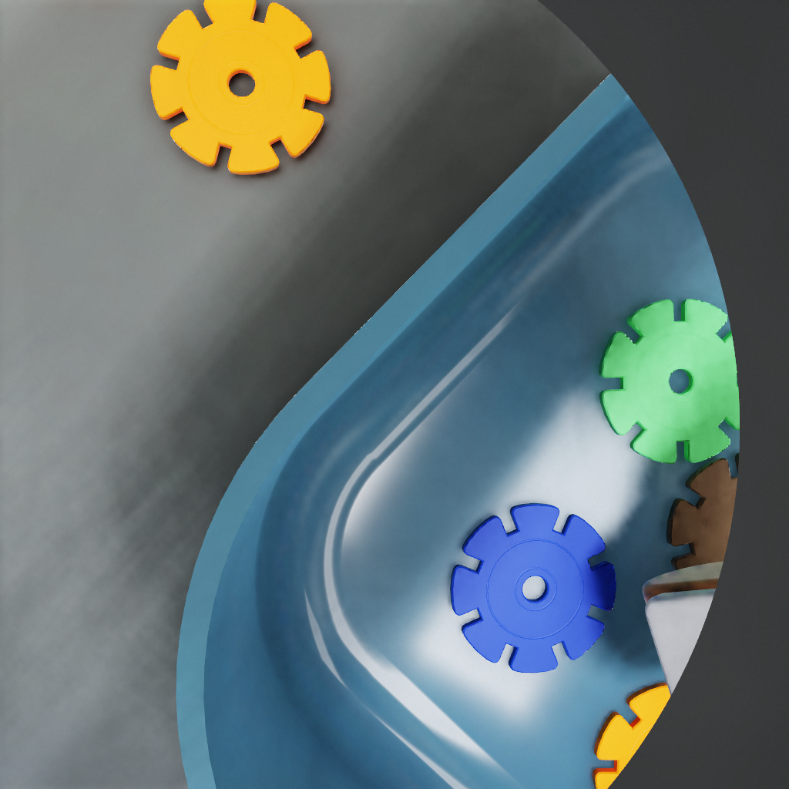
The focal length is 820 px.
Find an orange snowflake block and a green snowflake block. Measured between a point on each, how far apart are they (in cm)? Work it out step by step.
Orange snowflake block: at (283, 112), depth ≈ 14.9 cm
Green snowflake block: at (685, 340), depth ≈ 15.7 cm
Difference across the image ≈ 8.7 cm
Depth difference = 15.7 − 14.9 = 0.8 cm
Distance = √(difference across the image² + depth difference²) = √(8.7² + 0.8²) = 8.7 cm
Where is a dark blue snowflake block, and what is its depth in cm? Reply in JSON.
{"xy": [516, 625], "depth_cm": 15.4}
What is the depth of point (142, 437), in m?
0.150
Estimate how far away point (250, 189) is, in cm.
15.1
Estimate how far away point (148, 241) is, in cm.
14.9
